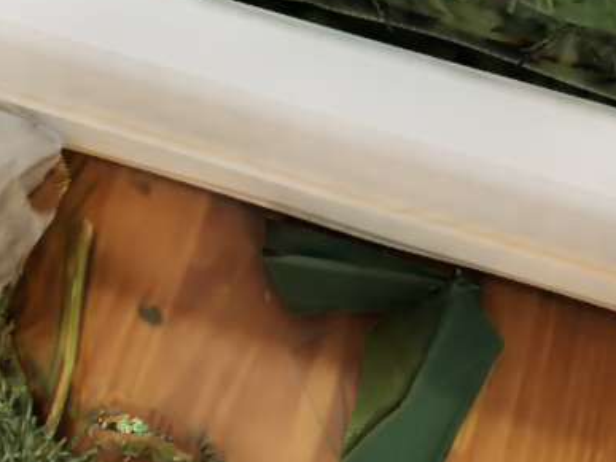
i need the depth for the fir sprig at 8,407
269 mm

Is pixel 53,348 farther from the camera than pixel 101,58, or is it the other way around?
Pixel 53,348

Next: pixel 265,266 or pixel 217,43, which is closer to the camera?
Pixel 217,43

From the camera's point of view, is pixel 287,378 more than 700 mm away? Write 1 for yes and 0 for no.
0

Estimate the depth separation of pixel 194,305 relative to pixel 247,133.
156 mm

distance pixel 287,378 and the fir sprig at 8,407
107 mm

